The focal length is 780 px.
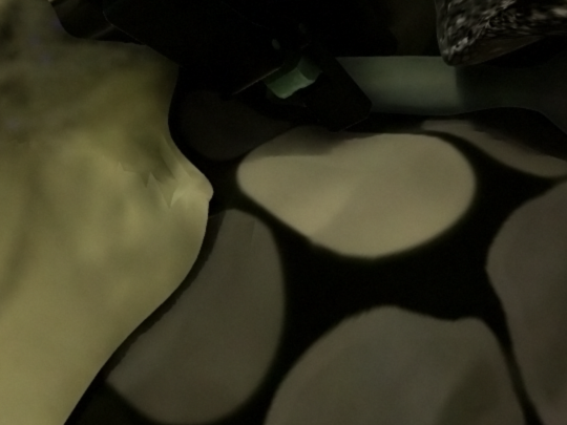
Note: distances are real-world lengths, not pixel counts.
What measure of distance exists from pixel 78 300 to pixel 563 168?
174 millimetres

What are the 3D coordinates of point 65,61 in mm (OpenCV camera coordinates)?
(-86, -60, 305)

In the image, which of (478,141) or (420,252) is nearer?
(420,252)

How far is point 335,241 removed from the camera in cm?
25.5

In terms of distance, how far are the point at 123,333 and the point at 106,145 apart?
0.212ft

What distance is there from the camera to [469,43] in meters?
0.252

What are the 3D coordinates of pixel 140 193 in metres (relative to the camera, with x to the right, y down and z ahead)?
(-0.048, -0.006, 0.260)

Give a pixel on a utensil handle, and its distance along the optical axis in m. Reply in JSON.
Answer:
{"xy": [389, 91], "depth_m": 0.320}

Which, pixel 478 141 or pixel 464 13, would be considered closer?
pixel 464 13

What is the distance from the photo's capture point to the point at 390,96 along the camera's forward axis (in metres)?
0.320

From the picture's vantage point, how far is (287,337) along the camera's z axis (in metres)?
0.254

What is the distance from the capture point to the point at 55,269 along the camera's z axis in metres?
0.267

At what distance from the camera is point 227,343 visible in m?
0.257

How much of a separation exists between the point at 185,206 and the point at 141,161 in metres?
0.025

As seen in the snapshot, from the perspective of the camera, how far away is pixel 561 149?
31.7 centimetres

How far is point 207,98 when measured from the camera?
1.067 ft

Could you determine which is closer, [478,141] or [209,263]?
[209,263]
